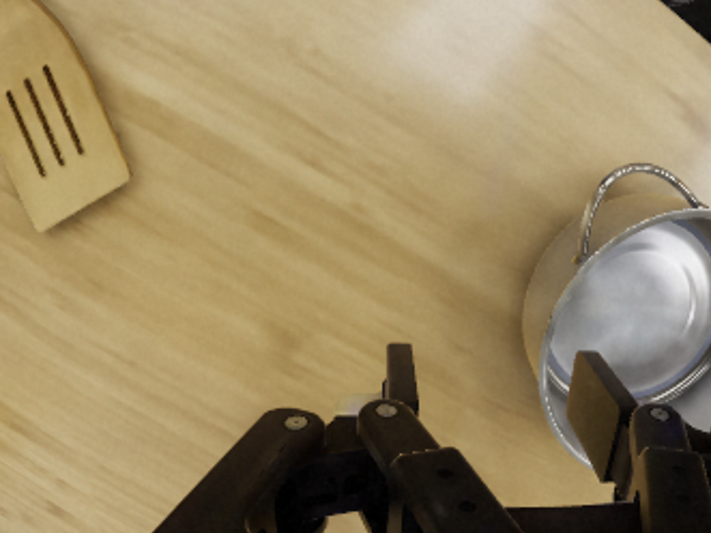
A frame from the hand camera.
the wooden slotted spatula located at [18, 61] z distance from camera = 239 millimeters
the point at [540, 140] depth (from camera) = 245 millimeters
camera depth of the point at [432, 18] = 233 millimeters
measured distance the wooden slotted spatula located at [18, 61] to the point at [409, 177] = 187 millimeters
the point at [669, 84] distance to camera = 233 millimeters
the point at [409, 177] depth estimate = 253 millimeters
the point at [585, 26] / the point at [44, 142] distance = 243 millimeters
